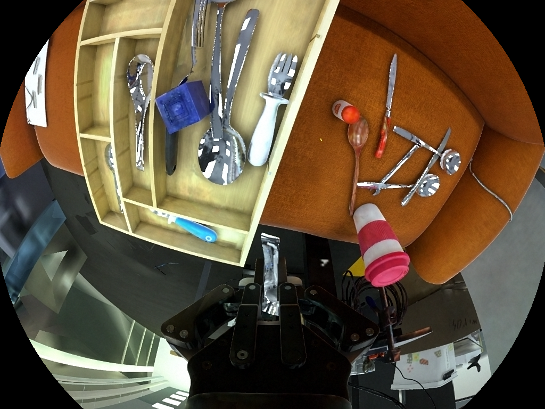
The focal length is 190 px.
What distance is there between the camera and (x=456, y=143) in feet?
0.961

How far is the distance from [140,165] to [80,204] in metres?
1.805

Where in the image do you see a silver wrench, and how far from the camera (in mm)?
(407, 155), 327 mm

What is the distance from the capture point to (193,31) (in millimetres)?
108

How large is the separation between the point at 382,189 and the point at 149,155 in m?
0.448

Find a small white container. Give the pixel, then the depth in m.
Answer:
(348,113), 0.246 m

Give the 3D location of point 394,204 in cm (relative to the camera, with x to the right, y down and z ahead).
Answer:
(30.6, -0.1, 41.5)

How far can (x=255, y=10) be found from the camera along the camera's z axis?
0.123 meters

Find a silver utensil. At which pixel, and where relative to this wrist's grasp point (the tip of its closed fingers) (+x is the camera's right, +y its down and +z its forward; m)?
(215, 99), offset (-0.058, -0.166, 0.000)

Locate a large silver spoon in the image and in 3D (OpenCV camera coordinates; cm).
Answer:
(219, 159), at (-6.7, -5.6, 23.0)

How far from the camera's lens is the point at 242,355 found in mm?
71

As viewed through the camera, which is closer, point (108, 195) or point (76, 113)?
point (76, 113)

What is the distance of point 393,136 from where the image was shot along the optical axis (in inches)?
12.30

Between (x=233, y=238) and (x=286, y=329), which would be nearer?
(x=286, y=329)

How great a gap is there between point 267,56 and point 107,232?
200.6 centimetres

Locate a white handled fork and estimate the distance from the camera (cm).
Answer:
(261, 134), 20.0 cm

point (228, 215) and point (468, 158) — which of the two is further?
point (468, 158)

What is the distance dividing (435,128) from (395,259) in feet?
0.956

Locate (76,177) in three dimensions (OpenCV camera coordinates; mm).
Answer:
(-1518, -209, 923)

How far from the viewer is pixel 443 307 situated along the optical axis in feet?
2.241

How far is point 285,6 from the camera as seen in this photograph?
12.1cm

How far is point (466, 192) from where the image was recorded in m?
0.346
